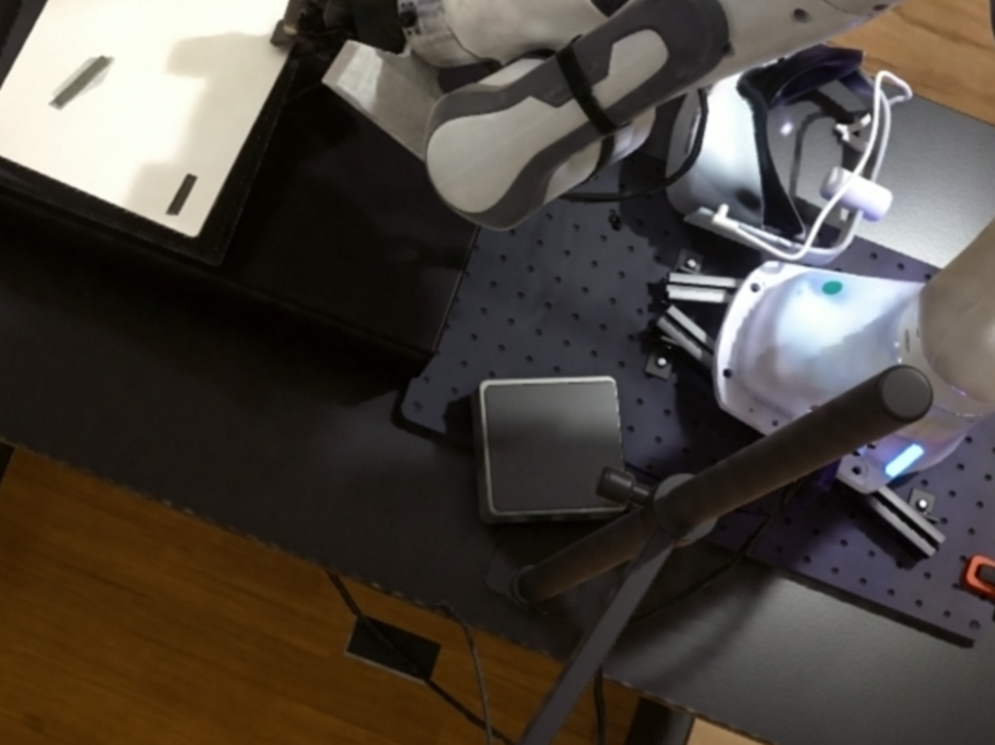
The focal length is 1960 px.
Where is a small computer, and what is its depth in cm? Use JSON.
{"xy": [545, 469], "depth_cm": 162.0}
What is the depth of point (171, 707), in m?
2.345
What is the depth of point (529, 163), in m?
1.281
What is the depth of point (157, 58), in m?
1.578
